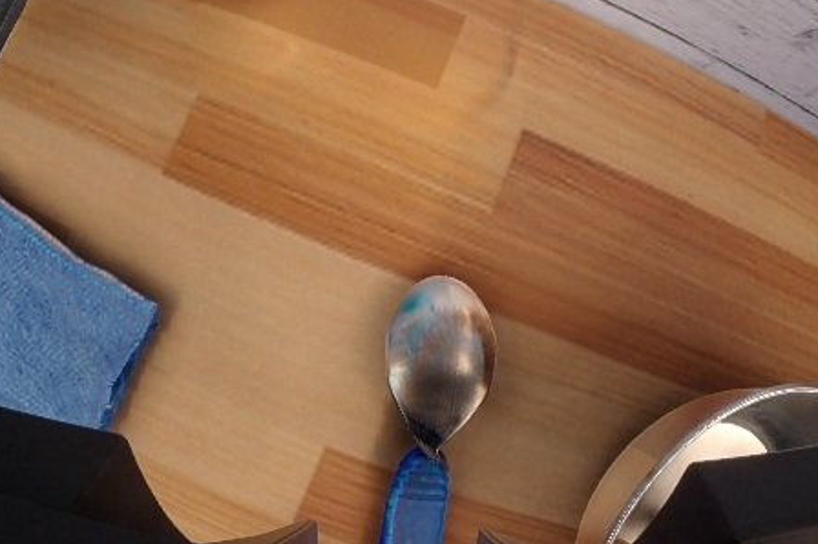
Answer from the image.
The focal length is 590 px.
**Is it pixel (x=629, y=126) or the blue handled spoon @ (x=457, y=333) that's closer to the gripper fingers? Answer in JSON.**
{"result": "blue handled spoon @ (x=457, y=333)"}

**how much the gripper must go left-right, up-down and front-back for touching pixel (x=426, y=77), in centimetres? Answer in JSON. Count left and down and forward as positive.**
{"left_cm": -0.5, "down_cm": -10.9, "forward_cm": 8.6}

